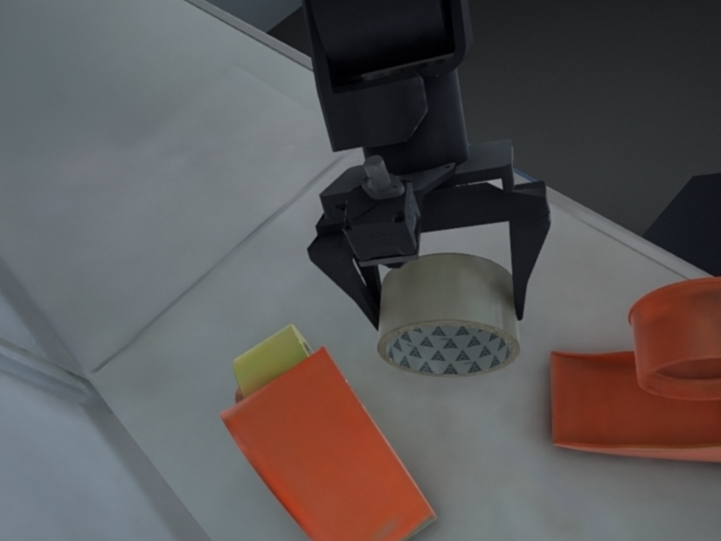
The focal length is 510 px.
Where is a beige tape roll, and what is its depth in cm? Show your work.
Location: (456, 319)
Edge pixels: (380, 315), (515, 315)
Span in pixels = 515 − 380 = 135 px
True span ≈ 8.0 cm
Distance = focal length × true span / span in pixels = 510 × 8.0 / 135 = 30.2 cm
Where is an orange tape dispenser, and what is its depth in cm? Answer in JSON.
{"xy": [680, 397], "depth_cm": 30.8}
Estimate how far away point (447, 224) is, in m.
0.262
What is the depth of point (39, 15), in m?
0.778
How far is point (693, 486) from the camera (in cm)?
34.2
